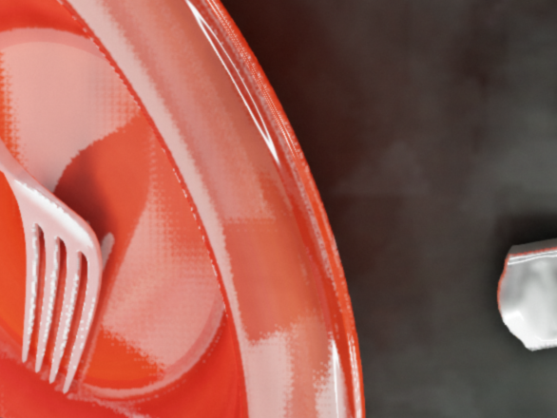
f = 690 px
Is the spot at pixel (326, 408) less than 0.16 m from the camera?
Yes
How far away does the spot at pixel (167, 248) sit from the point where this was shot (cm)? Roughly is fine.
15 cm
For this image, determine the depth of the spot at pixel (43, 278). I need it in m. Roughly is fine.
0.17 m
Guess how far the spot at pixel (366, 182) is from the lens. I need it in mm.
127 mm
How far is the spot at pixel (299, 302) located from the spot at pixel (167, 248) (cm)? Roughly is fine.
7 cm
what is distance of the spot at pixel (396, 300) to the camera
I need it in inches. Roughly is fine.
5 in
